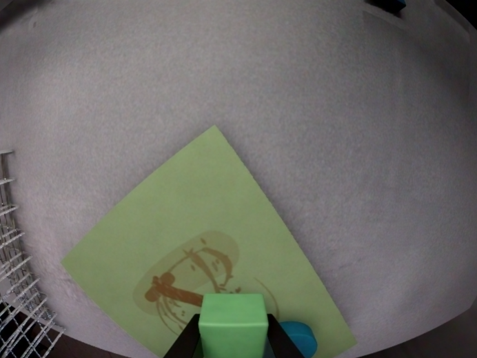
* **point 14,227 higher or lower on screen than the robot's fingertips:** higher
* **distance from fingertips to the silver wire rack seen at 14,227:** 25 cm
